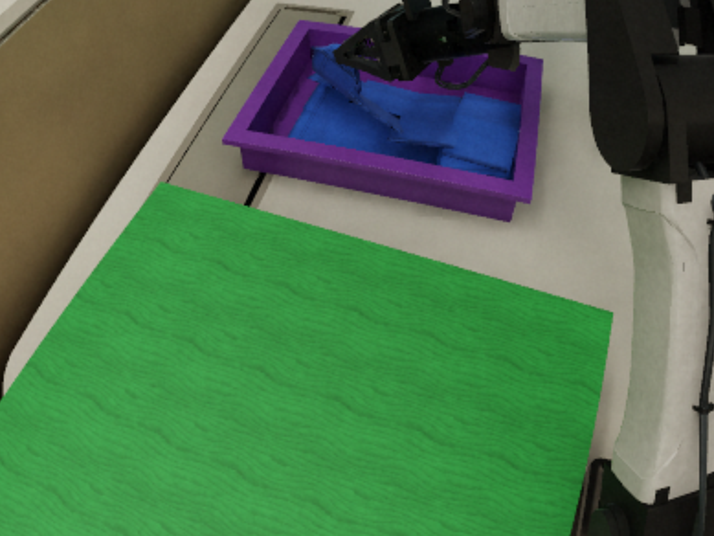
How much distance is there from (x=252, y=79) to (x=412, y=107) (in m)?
0.24

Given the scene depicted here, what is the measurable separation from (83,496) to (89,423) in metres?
0.06

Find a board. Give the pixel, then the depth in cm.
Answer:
[404, 461], 44.0 cm

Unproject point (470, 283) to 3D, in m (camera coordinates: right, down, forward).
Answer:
(0.097, 0.014, 0.537)

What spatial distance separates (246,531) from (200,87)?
660 mm

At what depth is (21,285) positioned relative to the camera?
638 millimetres

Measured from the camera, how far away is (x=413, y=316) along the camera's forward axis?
0.52m

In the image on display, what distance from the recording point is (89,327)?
50.5cm

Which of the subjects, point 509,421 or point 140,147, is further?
point 140,147

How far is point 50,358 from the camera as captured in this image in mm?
484

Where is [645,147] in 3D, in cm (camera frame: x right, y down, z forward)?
(14.4, -5.8, 29.2)

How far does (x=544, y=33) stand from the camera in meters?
0.43

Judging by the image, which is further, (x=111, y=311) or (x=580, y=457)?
(x=111, y=311)

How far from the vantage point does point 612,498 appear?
38.9 cm

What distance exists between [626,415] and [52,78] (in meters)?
0.63

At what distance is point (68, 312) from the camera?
513 mm

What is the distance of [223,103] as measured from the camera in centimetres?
84.6

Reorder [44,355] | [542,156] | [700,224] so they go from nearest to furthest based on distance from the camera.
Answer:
[700,224] < [44,355] < [542,156]
